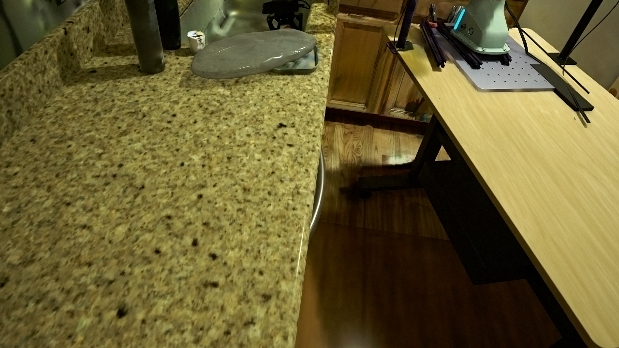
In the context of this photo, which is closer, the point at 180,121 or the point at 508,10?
the point at 180,121

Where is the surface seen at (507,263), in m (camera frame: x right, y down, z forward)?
(0.575, 0.259, 1.136)

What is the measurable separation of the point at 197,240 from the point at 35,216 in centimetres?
28.1

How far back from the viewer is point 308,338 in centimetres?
148.1

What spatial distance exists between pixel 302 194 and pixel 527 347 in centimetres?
133.5

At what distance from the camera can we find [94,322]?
559mm

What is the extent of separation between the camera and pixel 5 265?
0.60 metres

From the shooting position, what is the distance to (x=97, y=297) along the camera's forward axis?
58.5cm

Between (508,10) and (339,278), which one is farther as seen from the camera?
(339,278)

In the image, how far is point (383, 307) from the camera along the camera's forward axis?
1.60m

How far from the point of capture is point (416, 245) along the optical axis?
6.020 feet

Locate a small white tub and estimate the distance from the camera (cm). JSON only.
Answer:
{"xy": [198, 44], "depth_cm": 106.5}

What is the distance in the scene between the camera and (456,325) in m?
1.58

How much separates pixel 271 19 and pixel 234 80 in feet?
2.00

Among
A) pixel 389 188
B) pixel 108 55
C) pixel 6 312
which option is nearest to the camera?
pixel 6 312

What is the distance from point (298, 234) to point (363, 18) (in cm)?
154.2

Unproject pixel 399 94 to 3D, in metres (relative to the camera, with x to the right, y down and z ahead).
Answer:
(0.513, -0.450, 2.223)

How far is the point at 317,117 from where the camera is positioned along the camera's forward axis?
37.22 inches

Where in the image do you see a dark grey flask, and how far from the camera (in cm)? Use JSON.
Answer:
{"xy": [145, 41], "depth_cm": 93.7}
